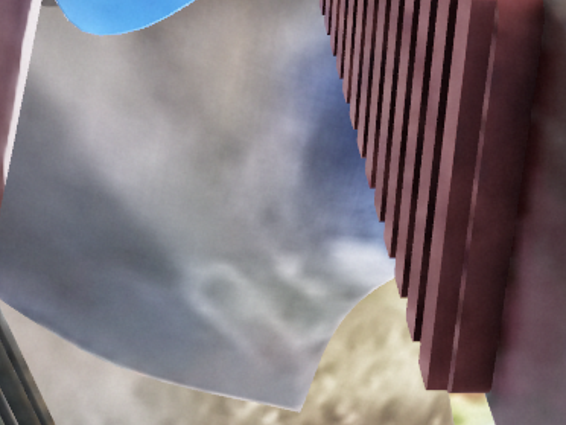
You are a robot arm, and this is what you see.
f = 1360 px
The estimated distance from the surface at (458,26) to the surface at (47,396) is 12.4 cm.
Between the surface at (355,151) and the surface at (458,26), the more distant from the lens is the surface at (355,151).
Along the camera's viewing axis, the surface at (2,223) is 14.8 cm out.
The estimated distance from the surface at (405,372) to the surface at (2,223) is 6.3 cm.
